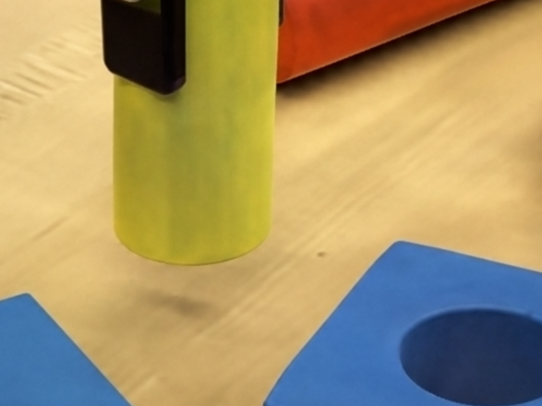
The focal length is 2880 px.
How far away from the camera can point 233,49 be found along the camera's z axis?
65.7 centimetres

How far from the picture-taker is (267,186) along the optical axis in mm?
687

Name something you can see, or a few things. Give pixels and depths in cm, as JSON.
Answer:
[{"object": "small yellow cylinder", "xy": [174, 215], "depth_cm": 67.7}]

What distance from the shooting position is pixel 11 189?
2.499ft

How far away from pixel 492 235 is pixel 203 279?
0.253 ft

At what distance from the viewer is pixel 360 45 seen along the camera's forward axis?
2.658ft

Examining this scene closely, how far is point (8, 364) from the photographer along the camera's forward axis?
2.052ft

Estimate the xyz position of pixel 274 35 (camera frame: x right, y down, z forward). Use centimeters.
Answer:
(0.1, -3.9, 66.8)

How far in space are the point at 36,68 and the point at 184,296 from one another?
0.12 m

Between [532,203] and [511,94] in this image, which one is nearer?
[532,203]

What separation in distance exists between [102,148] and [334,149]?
0.06 metres

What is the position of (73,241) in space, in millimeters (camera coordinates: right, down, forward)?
(-51, 10, 740)

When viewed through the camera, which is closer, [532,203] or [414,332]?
[414,332]

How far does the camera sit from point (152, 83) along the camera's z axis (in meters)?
0.66

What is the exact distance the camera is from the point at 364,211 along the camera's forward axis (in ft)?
2.47

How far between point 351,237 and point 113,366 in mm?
83

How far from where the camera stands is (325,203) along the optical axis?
75.7cm

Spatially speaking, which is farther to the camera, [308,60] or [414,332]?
[308,60]
